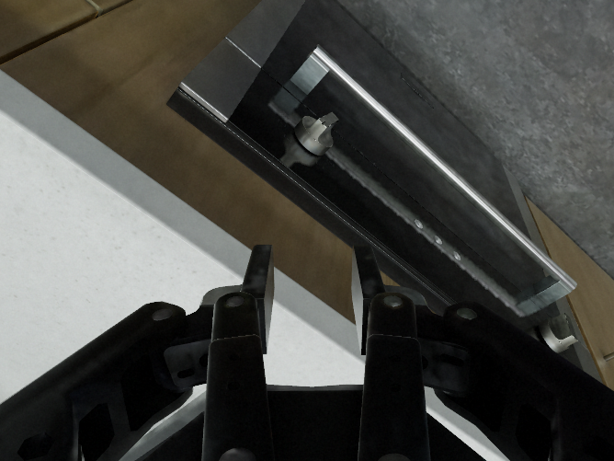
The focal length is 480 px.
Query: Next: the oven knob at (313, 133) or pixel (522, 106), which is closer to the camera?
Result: oven knob at (313, 133)
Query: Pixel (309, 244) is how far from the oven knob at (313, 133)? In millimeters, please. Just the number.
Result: 100
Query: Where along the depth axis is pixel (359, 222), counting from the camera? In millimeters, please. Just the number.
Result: 424
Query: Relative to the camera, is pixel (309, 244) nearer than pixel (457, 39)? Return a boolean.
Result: true
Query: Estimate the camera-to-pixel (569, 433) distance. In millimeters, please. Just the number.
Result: 89
